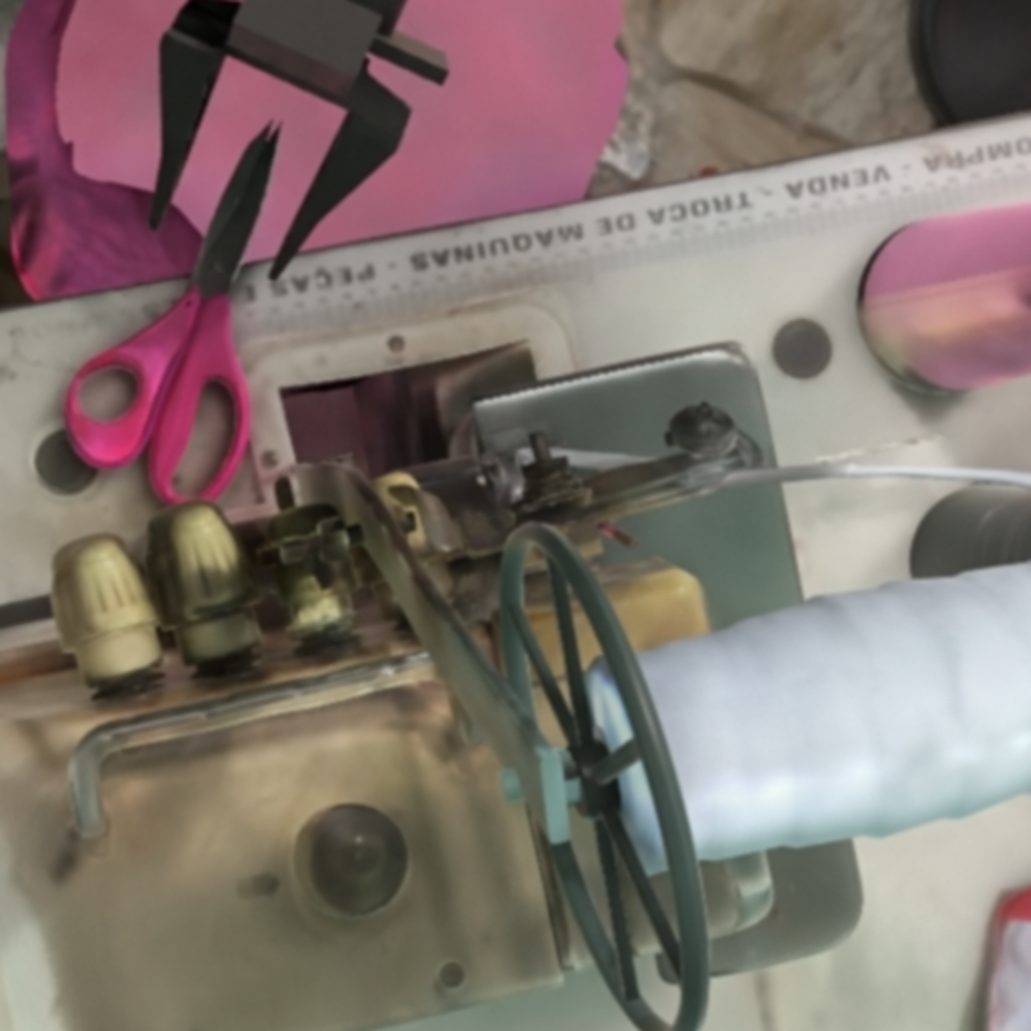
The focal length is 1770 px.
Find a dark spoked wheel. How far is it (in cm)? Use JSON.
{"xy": [677, 852], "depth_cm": 30.8}
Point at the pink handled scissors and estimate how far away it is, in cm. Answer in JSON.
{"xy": [206, 327], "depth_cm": 69.2}
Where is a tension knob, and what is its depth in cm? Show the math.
Position in the image: (213, 621)
Opposite edges: (178, 503), (223, 654)
Size in pixels = √((223 − 178)² + (654 − 503)²) = 158 px
Actual size ≈ 4.6 cm
Distance from the camera = focal length × actual size ÷ size in pixels = 1770 × 4.6 ÷ 158 = 51.5 cm
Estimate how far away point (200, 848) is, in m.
0.50
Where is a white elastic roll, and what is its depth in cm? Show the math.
Position in the image: (992, 687)
Opposite edges: (944, 577), (997, 803)
Size in pixels = √((997 − 944)² + (803 − 577)²) = 232 px
Actual size ≈ 4.7 cm
Distance from the camera = focal length × actual size ÷ size in pixels = 1770 × 4.7 ÷ 232 = 35.9 cm
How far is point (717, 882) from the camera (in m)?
0.51
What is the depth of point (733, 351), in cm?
62.2
